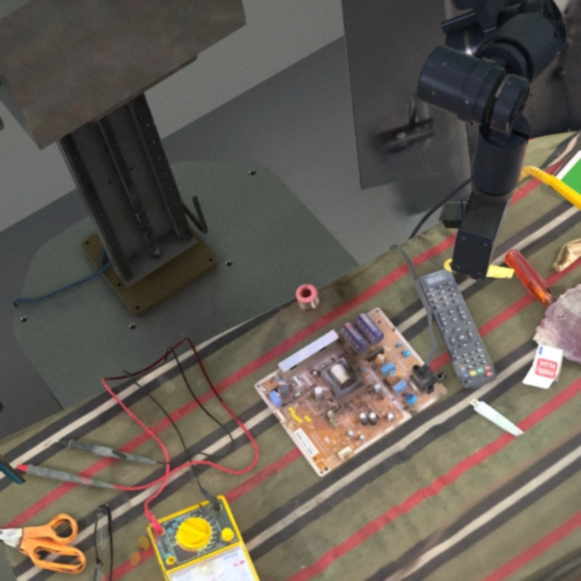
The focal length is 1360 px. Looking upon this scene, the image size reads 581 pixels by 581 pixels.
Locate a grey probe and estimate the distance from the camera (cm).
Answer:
(84, 447), 173.7 cm

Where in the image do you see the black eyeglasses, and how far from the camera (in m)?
(101, 518), 1.673 m

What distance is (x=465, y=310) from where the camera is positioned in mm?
1760

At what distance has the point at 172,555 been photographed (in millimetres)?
1606

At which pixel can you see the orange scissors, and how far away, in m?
[24, 540], 1.680 m

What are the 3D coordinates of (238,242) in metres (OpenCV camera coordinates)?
(-0.090, -0.082, 2.329)

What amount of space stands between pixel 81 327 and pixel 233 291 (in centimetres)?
26.3

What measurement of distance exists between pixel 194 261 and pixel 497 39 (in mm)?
896

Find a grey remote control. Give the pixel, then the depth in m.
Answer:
[449, 300], 1.771 m

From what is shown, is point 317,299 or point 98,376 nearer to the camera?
point 317,299

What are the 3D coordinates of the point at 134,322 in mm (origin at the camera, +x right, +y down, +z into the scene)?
(-261, 54, 2271)

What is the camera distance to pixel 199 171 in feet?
7.957

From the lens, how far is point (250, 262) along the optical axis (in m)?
2.303

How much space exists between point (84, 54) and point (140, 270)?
2.591ft

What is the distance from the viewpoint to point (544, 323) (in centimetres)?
174.0

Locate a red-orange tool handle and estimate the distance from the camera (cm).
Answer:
(533,287), 175.6 cm

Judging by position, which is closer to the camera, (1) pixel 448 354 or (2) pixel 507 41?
(2) pixel 507 41

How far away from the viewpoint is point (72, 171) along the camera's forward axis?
2024mm

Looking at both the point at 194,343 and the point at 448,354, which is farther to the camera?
the point at 194,343

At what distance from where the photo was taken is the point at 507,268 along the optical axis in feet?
5.633

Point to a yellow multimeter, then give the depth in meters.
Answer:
(216,538), 1.612 meters

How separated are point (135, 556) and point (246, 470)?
6.73 inches

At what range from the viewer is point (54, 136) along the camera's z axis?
156.2 centimetres
